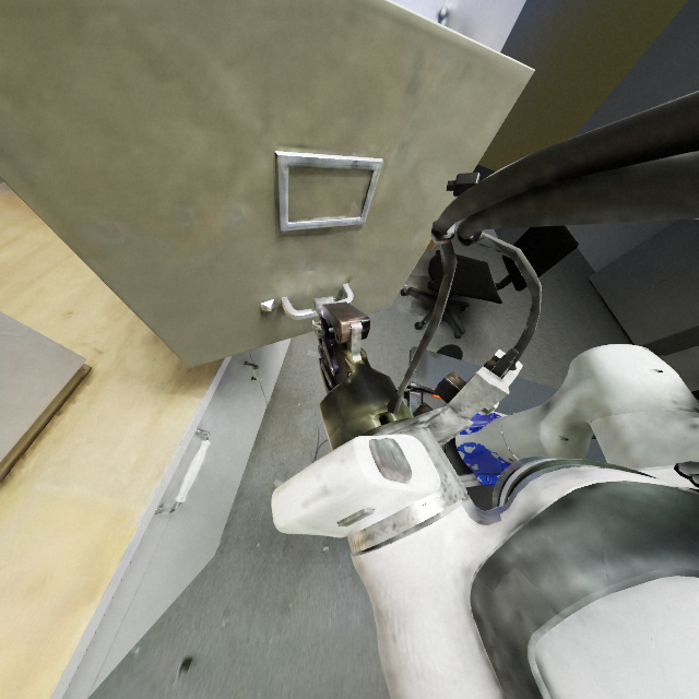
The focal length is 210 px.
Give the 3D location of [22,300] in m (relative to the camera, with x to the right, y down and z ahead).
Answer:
(-0.606, -0.090, 0.393)

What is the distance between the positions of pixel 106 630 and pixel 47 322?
19.88 inches

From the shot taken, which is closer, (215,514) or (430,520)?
(430,520)

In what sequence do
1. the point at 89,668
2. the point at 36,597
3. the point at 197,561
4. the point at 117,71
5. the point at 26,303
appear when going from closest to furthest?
the point at 117,71 → the point at 36,597 → the point at 89,668 → the point at 26,303 → the point at 197,561

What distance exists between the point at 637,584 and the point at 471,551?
0.054m

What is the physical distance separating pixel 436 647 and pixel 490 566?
42 millimetres

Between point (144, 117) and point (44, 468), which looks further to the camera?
point (44, 468)

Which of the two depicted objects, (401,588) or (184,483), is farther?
(184,483)

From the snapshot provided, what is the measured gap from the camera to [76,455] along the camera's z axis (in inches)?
12.24

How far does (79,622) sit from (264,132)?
52.9 centimetres

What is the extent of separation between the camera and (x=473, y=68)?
153 mm

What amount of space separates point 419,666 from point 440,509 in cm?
5.8

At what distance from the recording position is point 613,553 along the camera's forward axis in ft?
0.238

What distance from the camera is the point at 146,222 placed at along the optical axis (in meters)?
0.137

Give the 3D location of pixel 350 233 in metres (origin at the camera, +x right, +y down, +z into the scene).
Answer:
(0.001, -0.122, 0.223)

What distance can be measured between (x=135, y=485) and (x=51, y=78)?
1.402 ft

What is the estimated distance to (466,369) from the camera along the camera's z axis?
0.781 metres

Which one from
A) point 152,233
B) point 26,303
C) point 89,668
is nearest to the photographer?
point 152,233

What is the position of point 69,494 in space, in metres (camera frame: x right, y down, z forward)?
(-0.384, 0.198, 0.291)

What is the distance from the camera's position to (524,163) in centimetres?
2.7

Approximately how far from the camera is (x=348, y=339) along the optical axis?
7.20 inches

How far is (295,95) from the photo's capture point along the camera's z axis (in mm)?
122

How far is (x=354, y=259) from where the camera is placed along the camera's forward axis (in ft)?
0.852
